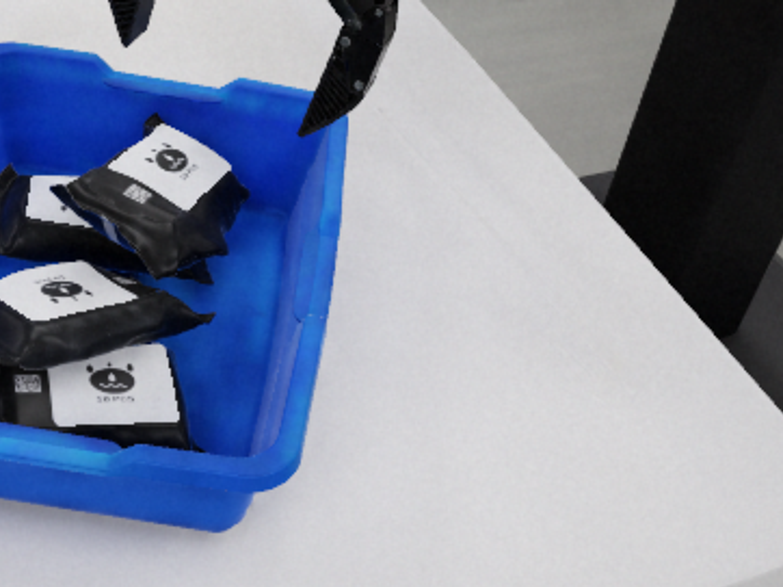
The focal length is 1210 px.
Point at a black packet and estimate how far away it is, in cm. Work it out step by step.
Location: (150, 209)
Edge pixels: (112, 156), (228, 251)
Span in pixels = √((228 − 112)² + (251 − 156)²) = 150 px
Physical span ≈ 8.9 cm
Depth = focal length × physical span / span in pixels = 1210 × 8.9 / 150 = 71.8 cm
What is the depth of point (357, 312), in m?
0.739
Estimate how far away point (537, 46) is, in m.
2.544
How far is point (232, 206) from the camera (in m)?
0.734
